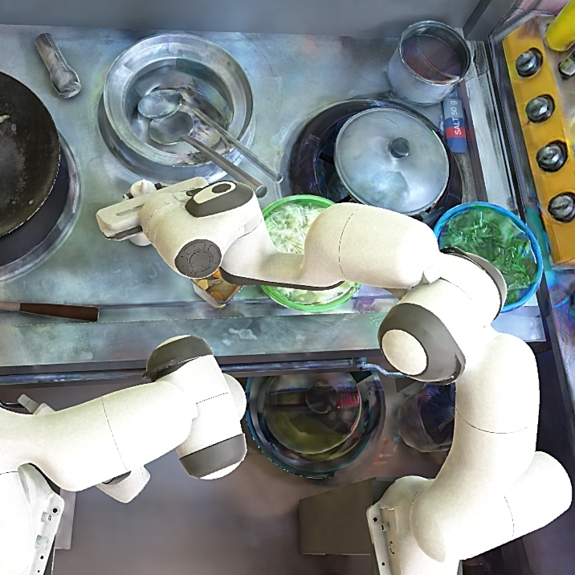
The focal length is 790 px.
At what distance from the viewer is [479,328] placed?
1.042 meters

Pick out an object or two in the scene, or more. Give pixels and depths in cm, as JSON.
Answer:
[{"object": "metal canister", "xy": [417, 74], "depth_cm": 178.0}, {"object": "black wok", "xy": [32, 140], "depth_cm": 152.5}, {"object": "metal pot lid", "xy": [372, 150], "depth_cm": 160.8}]

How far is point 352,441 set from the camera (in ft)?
7.344

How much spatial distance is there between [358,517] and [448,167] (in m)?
0.747

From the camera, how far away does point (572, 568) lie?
1.700m

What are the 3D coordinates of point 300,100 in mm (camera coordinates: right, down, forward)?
(30, -419, 1765)

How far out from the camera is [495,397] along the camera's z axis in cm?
102.9

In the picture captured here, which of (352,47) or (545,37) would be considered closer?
(545,37)

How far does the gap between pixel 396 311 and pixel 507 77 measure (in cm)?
100.1

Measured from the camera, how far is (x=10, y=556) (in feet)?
3.321

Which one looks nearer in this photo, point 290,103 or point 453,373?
point 453,373

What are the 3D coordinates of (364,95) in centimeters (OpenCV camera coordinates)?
(17.7, -43.9, 180.3)

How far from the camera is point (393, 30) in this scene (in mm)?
1844

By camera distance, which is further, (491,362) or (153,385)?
(153,385)

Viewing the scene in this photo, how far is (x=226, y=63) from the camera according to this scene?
1.679 meters

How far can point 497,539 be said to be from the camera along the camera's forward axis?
45.33 inches

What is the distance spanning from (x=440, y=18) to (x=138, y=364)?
1.046m

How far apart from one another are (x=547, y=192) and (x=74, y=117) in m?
1.003
